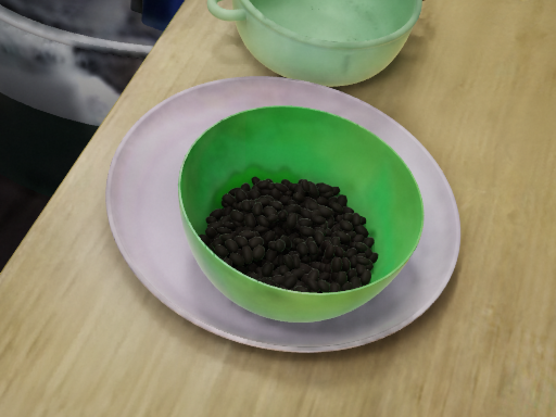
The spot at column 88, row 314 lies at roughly 0.632 metres from the camera.
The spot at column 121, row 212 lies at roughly 0.673 metres from the camera.
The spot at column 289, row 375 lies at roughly 0.626 metres from the camera.
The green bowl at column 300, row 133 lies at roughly 0.691 metres from the camera.
